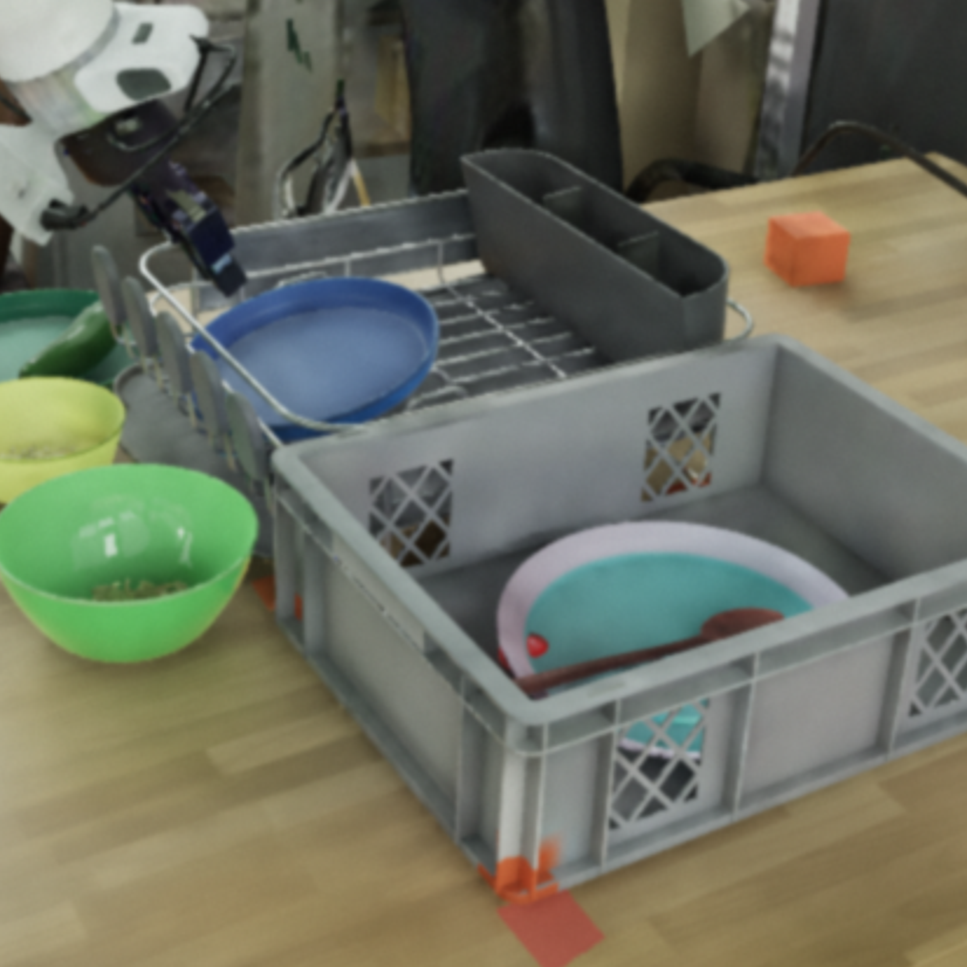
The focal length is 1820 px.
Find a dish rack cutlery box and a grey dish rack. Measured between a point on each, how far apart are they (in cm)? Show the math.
Dish rack cutlery box: at (525, 232), depth ≈ 139.8 cm
Grey dish rack: at (331, 235), depth ≈ 142.1 cm
Gap in the image plane ≈ 15.2 cm
Depth gap = 142.1 - 139.8 = 2.3 cm
Straight-line distance = √(gap in the image plane² + depth gap²) = √(15.2² + 2.3²) = 15.4 cm
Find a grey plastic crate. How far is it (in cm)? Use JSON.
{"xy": [396, 659], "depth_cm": 100.1}
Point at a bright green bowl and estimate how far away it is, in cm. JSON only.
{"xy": [33, 530], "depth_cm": 112.2}
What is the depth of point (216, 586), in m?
1.050
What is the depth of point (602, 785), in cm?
91.8
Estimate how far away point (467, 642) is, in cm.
91.7
